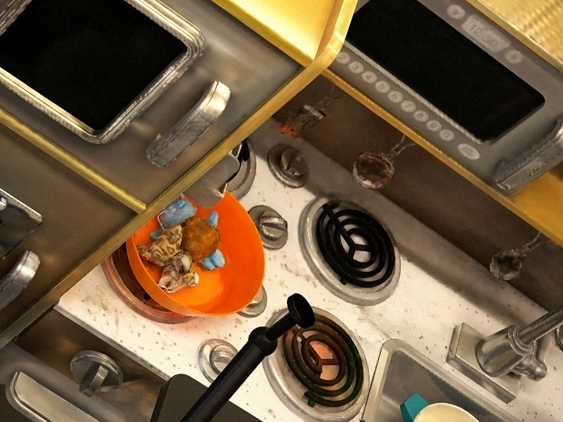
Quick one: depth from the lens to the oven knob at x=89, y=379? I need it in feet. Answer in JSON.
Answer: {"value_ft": 6.2}
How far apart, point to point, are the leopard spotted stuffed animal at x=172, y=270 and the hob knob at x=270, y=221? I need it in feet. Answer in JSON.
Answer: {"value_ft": 0.6}
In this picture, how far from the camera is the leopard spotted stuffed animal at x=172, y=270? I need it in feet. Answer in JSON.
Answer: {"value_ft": 6.2}
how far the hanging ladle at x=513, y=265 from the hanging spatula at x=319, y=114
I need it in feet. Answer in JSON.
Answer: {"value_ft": 0.9}
